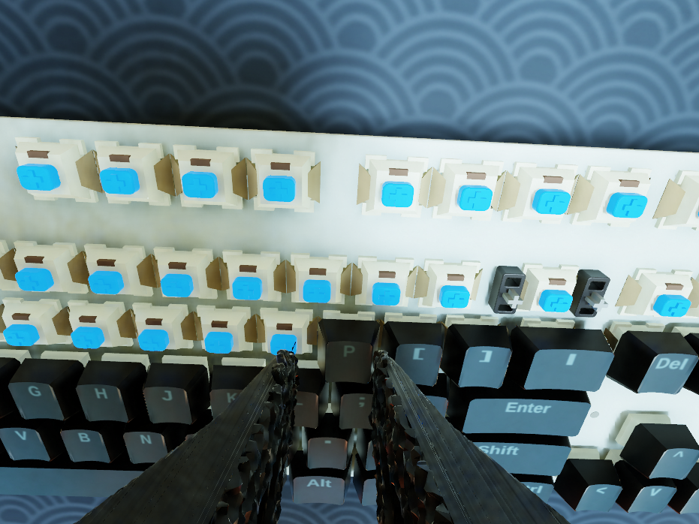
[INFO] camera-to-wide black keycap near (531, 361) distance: 10 cm.
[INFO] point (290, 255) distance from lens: 10 cm.
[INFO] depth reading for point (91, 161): 9 cm.
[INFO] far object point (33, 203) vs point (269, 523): Point (33, 203).
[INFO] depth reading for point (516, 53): 12 cm.
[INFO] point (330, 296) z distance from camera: 11 cm.
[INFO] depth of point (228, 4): 11 cm.
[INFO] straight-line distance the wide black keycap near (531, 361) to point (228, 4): 14 cm.
